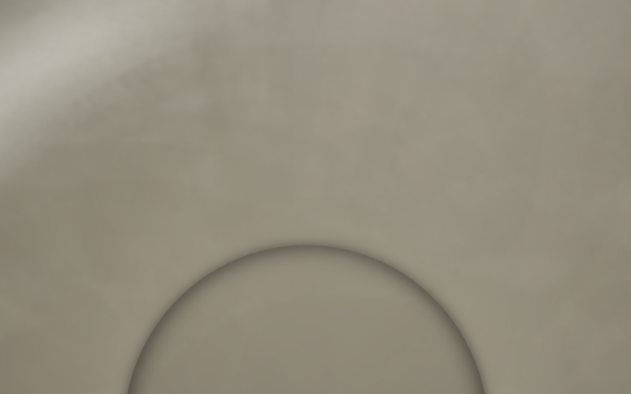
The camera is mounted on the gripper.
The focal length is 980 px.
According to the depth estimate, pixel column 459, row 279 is 133 millimeters from the camera.
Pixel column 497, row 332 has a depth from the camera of 130 millimeters.
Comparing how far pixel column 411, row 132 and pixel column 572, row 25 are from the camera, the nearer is pixel column 572, row 25.
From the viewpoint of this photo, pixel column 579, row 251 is 99 millimeters away.
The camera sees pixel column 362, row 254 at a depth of 147 millimeters.
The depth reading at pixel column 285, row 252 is 147 millimeters.
